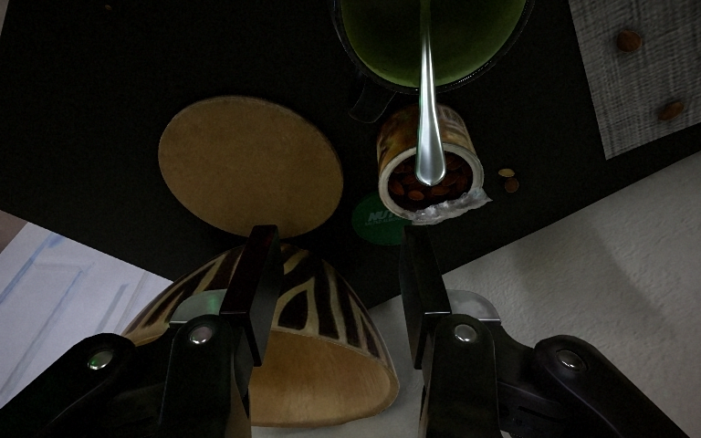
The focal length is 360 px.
Input: Can you tell how far the almond @ [668, 115] is from the camera?
(1) 54.4 cm
(2) 30.8 cm
Output: 2
Input: Tell me if the round tan board @ [289, 168] is beyond 80 cm from the camera.
(1) No
(2) Yes
Output: 1
Input: Which is farther away in this picture, the spoon @ [429, 131] or point [20, 260]?
(1) point [20, 260]
(2) the spoon @ [429, 131]
Output: 1
Input: Give me the range from the camera to point [298, 162].
(1) 73.7 cm
(2) 8.1 cm
(3) 35.4 cm
(4) 17.0 cm
Output: 3
